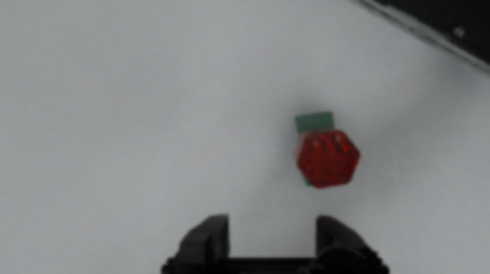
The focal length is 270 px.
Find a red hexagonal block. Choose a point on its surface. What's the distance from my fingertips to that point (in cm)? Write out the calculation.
Where the fingertips would meet: at (273, 237), depth ≈ 16.5 cm
Red hexagonal block: at (313, 150), depth ≈ 18.5 cm
Forward = object depth - fingertip depth = 18.5 - 16.5 = 2.0 cm
Right of the fingertips ≈ 2.8 cm
Down from the fingertips ≈ -5.0 cm
Straight-line distance = √(forward² + right² + down²) = √(2.0² + 2.8² + (-5.0)²) = 6.1 cm
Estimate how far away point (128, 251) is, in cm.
26.7
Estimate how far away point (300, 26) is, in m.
0.246
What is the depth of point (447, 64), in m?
0.248
